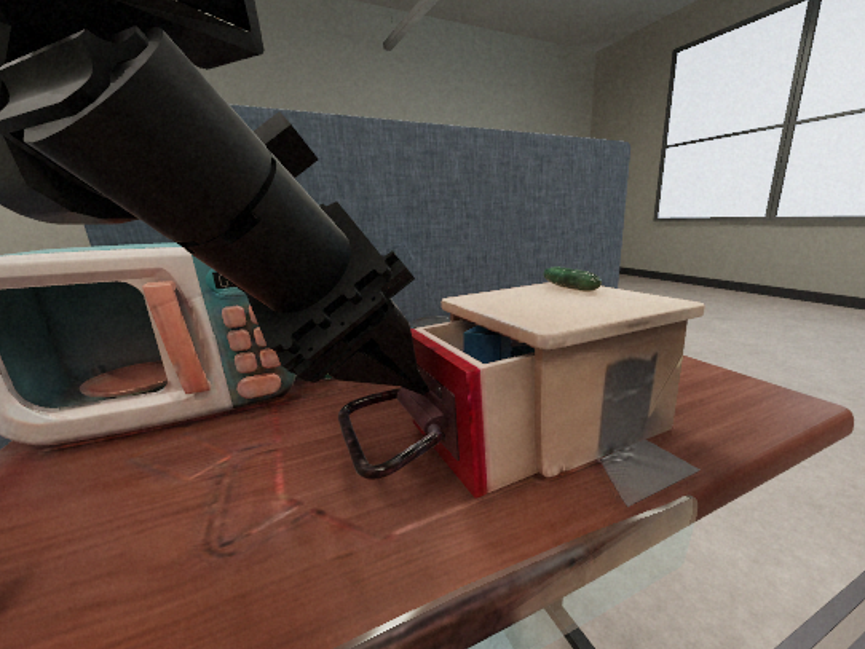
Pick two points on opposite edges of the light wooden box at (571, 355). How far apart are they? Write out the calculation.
Physical size: about 14.7 cm
Opposite edges: (568, 470), (573, 290)
Size in pixels = sqrt((573 - 568)^2 + (470 - 290)^2) = 180 px
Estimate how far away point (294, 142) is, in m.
0.236
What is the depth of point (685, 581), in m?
0.937
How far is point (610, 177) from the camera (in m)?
0.661
